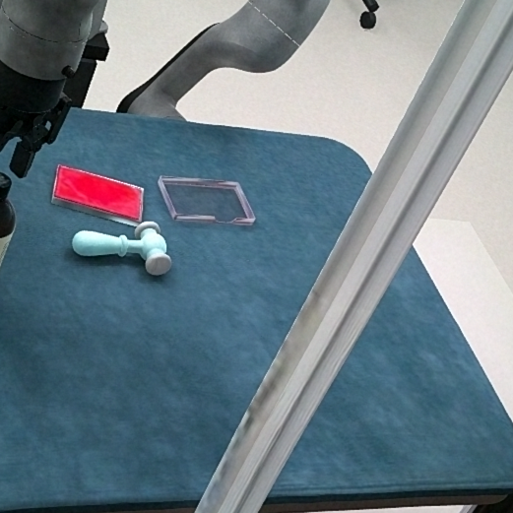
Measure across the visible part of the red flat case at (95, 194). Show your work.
True span ≈ 12.3 cm
Edge pixels: (54, 183), (142, 208)
Apparent span = sqrt((142 - 54)^2 + (208 - 183)^2) = 91 px
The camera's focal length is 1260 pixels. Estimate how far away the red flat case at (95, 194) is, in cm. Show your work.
Distance from the camera = focal length * true span / apparent span = 1260 * 12.3 / 91 = 170.3 cm
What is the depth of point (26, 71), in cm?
123.1
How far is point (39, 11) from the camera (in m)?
1.195
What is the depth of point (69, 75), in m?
1.241
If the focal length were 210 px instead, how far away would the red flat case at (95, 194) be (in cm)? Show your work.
Distance from the camera = focal length * true span / apparent span = 210 * 12.3 / 91 = 28.4 cm
